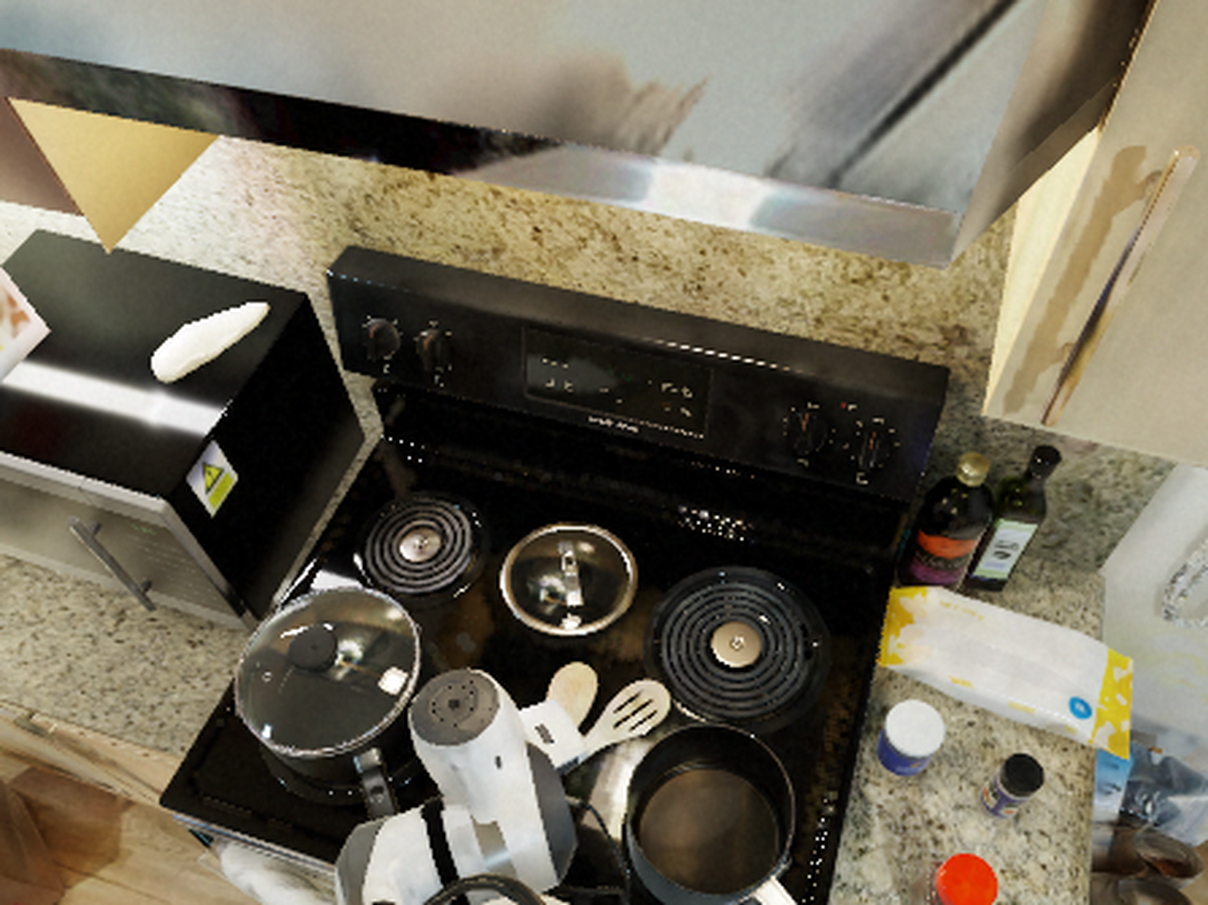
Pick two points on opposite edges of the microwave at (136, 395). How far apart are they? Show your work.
Actual size ≈ 46.8 cm
Endpoints: (39, 564), (210, 270)
Size in the image = √((210 - 39)² + (564 - 270)²) = 340 px
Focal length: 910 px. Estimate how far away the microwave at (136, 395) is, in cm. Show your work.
Depth = focal length · actual size / size in the image = 910 · 46.8 / 340 = 125.3 cm
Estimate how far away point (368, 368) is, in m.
1.20
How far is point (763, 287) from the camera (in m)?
1.03
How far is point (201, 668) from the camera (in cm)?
121.2
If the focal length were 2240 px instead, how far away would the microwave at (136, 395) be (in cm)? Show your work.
Depth = focal length · actual size / size in the image = 2240 · 46.8 / 340 = 308.3 cm
